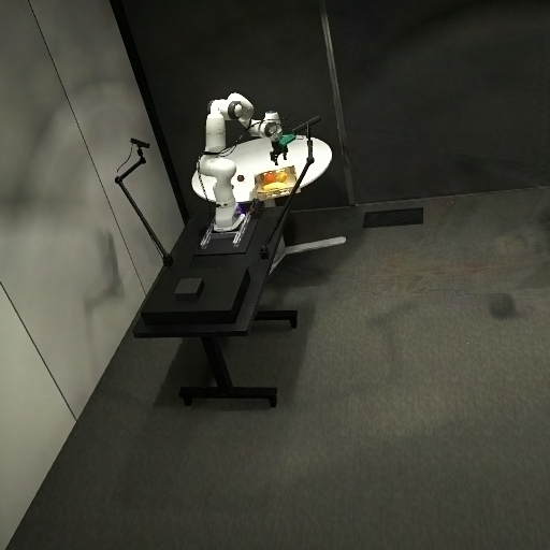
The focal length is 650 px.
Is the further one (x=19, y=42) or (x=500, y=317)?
(x=500, y=317)

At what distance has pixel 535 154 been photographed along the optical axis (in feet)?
15.757

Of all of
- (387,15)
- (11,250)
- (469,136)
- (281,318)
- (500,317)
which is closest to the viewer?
(11,250)

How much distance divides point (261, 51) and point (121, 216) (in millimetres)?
1567

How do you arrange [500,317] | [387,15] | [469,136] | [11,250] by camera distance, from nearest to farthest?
[11,250] < [500,317] < [387,15] < [469,136]

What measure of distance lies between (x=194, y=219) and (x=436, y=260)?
1692 mm

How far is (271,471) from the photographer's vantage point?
3.293 m

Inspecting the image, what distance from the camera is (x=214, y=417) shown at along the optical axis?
12.090ft

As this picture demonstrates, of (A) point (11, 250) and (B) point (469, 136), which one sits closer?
(A) point (11, 250)

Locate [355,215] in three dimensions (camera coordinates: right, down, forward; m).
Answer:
(0.644, -0.480, 5.210)

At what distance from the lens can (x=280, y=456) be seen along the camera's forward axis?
11.023ft

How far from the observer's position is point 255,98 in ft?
16.166

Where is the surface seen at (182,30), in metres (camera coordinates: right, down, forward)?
(-0.678, -1.784, 4.728)

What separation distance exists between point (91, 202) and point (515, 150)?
306.8 cm

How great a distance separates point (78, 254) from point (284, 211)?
4.636 feet

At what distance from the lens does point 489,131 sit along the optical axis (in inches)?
187.46

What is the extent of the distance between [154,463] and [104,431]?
45.2 cm

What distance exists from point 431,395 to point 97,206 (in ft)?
7.904

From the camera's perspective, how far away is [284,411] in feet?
11.841

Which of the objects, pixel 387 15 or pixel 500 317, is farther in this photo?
pixel 387 15

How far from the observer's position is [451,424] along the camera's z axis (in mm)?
3300

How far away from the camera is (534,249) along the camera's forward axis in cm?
435.7

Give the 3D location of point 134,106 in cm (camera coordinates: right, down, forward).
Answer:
(-104.8, -125.7, 484.4)
